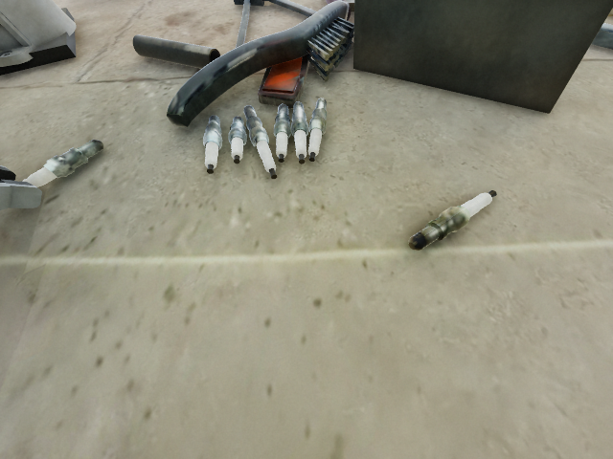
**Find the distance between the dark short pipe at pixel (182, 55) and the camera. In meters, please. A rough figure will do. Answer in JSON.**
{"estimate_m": 0.31}

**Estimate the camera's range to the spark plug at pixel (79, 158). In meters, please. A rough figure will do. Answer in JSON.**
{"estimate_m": 0.22}

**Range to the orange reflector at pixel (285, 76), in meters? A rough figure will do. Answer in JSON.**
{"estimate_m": 0.28}

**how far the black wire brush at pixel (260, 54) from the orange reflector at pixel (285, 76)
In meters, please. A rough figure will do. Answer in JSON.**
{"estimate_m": 0.04}

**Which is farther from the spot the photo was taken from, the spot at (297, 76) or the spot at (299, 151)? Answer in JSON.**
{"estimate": "spot at (297, 76)"}

